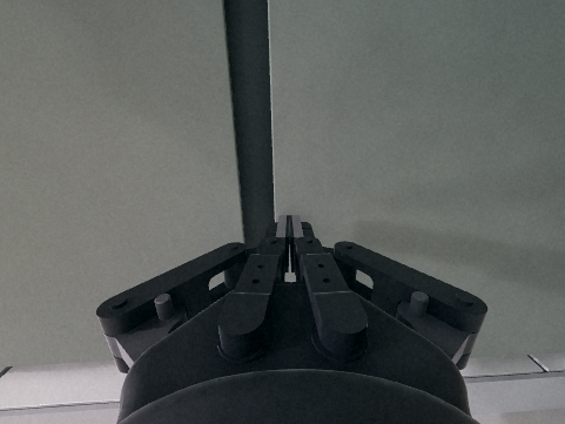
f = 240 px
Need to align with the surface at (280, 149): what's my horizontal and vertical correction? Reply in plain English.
For the TCP to aim directly at the surface at (280, 149), the required in-plane correction is 0.6 cm to the left and 5.0 cm up.
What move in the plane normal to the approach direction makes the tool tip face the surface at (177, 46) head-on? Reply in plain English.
In the wrist camera view, aligning the jaws with the surface at (177, 46) takes a move of 7.3 cm to the left and 11.4 cm up.
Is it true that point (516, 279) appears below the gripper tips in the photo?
Yes.
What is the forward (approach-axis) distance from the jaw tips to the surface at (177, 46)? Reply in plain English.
Ignoring sideways offset, the surface at (177, 46) is ahead of the fingertips along the gripper's pointing direction by 4.5 cm.
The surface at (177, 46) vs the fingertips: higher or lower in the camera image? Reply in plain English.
The surface at (177, 46) is higher in the camera image.
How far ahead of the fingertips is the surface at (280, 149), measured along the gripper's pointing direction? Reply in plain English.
The gripper's remaining advance to be level with the surface at (280, 149) is 2.6 cm.
